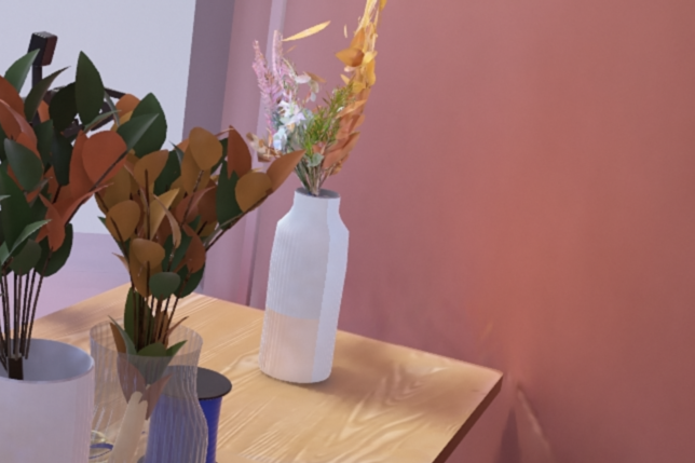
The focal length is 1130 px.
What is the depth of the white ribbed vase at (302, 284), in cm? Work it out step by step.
Actual span ≈ 9.5 cm
Edges: (268, 280), (342, 289)
Apparent span = √((342 - 268)² + (289 - 280)²) = 75 px
Distance = focal length · actual span / apparent span = 1130 · 9.5 / 75 = 143.1 cm
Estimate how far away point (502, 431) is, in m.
1.622
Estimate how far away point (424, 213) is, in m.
1.938
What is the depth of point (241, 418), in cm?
131.8
